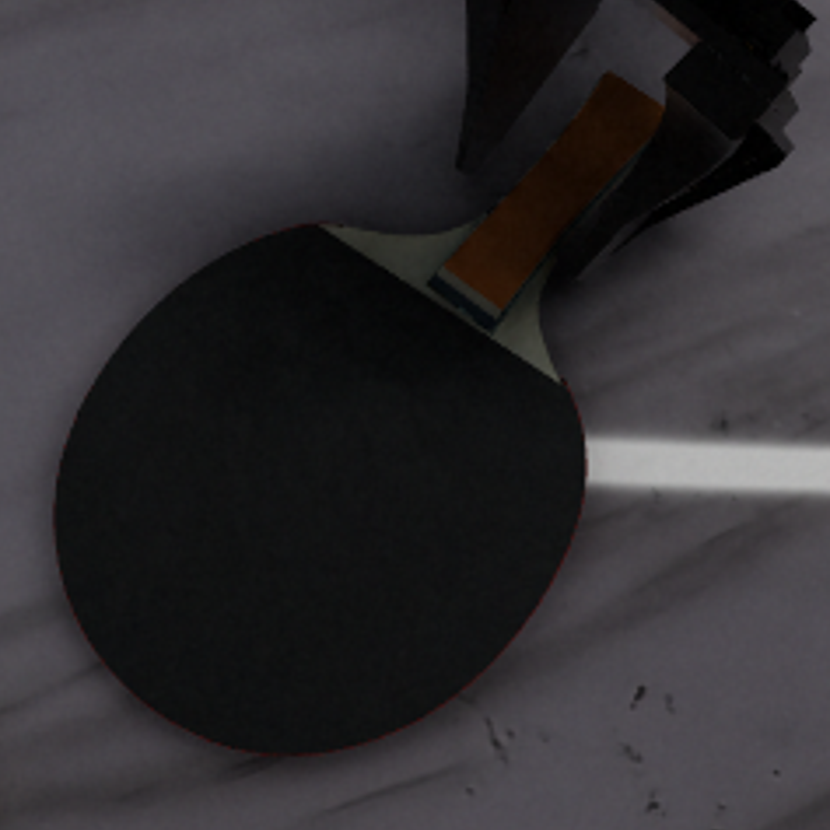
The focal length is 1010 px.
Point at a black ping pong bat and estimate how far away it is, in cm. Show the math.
Position in the image: (341, 474)
Edges: (304, 224), (505, 647)
Size in pixels = √((505 - 304)² + (647 - 224)²) = 468 px
Real size ≈ 14.3 cm
Depth = focal length · real size / size in pixels = 1010 · 14.3 / 468 = 30.9 cm
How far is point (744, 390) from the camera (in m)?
0.315
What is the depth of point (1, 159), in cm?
33.2
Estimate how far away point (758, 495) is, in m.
0.303
